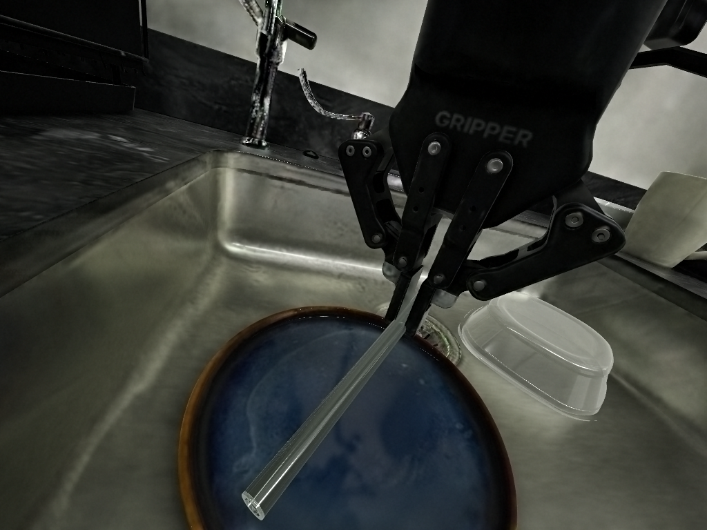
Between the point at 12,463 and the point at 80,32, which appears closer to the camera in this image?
the point at 12,463

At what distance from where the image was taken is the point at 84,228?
13.2 cm

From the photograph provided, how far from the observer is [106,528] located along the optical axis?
0.132m

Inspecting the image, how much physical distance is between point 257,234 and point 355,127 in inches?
9.35

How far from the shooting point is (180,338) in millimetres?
235

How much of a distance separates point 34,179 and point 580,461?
42.4 centimetres

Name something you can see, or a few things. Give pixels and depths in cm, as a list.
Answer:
- clear plastic container [531, 324]: 33.6 cm
- straw [284, 465]: 9.4 cm

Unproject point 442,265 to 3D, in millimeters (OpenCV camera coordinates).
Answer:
(44, 0, 137)

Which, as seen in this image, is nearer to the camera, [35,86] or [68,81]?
[35,86]

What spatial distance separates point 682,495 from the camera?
0.234m

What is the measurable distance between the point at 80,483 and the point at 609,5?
28.2cm

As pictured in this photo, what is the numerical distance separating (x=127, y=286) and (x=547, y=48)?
0.236 m

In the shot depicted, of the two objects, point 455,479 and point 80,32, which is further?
point 80,32

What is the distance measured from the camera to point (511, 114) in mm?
106

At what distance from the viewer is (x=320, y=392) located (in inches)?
8.54

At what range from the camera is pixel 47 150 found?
0.176 metres

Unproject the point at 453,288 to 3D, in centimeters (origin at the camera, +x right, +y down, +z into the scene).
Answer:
(5.1, 1.2, 14.4)

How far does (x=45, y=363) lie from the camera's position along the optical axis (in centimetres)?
12.5
